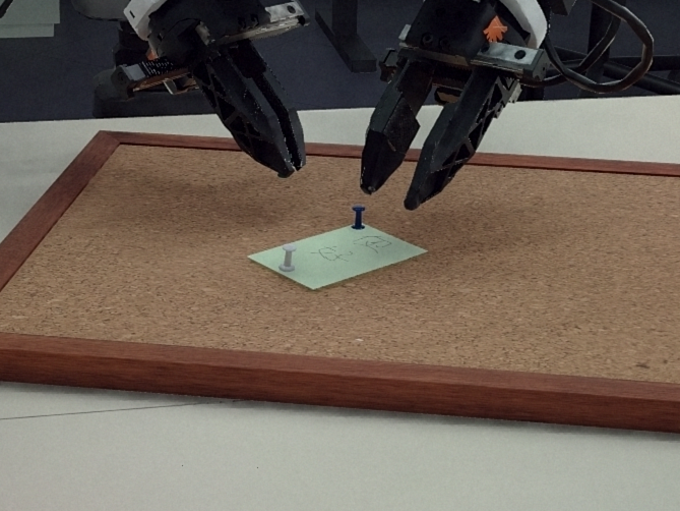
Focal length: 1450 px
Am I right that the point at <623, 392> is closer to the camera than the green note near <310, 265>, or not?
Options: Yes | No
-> Yes
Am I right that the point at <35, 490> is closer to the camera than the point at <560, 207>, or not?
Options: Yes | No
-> Yes
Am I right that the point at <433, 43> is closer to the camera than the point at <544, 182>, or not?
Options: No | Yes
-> Yes
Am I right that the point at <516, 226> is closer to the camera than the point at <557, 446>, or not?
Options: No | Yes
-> No
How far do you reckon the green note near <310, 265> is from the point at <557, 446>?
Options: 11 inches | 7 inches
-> 7 inches
